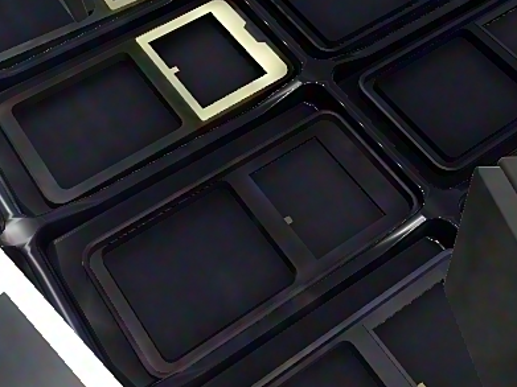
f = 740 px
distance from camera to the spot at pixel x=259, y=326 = 0.221 metres.
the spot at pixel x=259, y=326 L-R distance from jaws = Right by 0.023 metres.
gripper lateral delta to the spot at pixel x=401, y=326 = Right by 0.066 metres.
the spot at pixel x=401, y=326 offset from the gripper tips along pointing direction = 0.078 metres.
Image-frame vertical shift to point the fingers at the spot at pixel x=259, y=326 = Down.
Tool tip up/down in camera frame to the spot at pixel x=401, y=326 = Down.
